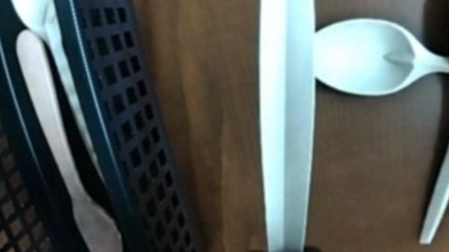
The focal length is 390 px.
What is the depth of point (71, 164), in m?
0.211
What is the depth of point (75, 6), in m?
0.111
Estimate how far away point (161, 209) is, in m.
0.178
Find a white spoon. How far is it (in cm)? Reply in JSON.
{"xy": [382, 49], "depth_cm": 19.0}
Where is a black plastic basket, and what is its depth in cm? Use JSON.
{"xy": [137, 173], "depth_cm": 15.9}
